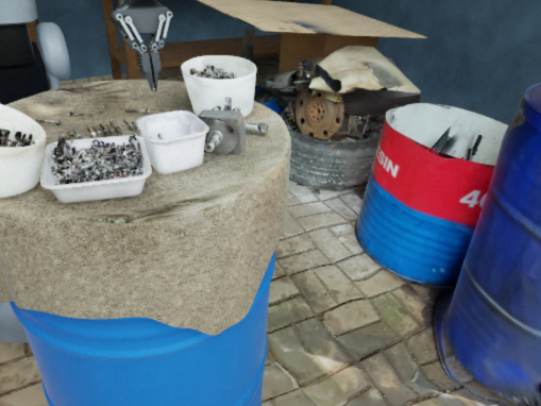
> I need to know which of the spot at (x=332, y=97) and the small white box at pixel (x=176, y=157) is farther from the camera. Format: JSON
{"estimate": "spot at (x=332, y=97)"}
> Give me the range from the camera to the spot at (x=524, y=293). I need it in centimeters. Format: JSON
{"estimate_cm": 120.5}
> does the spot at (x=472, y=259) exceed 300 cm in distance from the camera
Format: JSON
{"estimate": false}
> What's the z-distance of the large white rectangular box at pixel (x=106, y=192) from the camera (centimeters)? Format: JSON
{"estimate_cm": 62.7}
